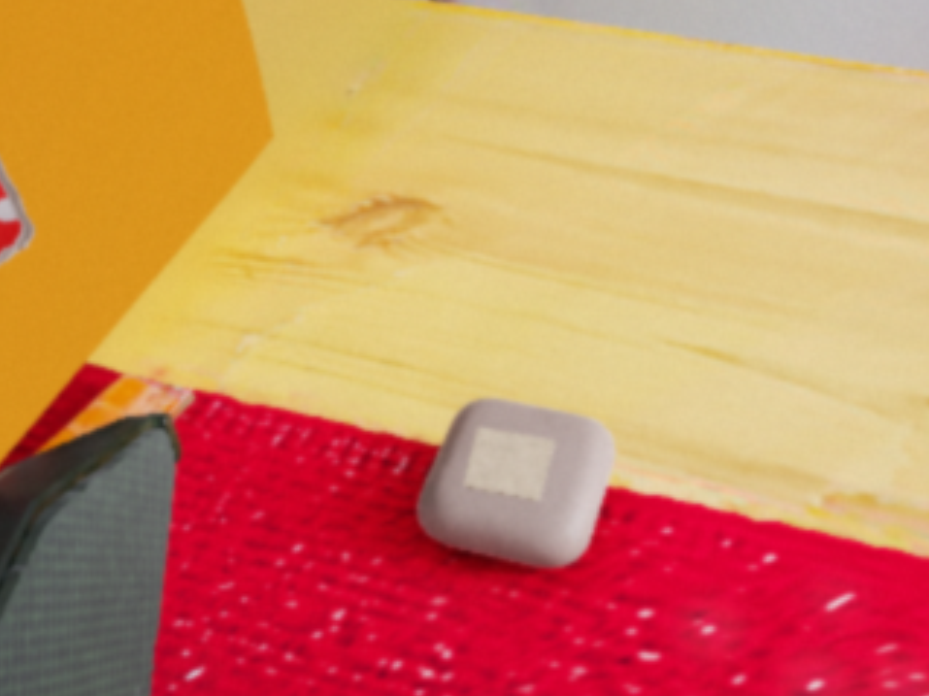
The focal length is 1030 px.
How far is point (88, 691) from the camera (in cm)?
8.2
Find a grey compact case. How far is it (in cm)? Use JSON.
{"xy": [551, 505], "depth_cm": 29.3}
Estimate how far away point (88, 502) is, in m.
0.085
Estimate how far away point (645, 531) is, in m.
0.309
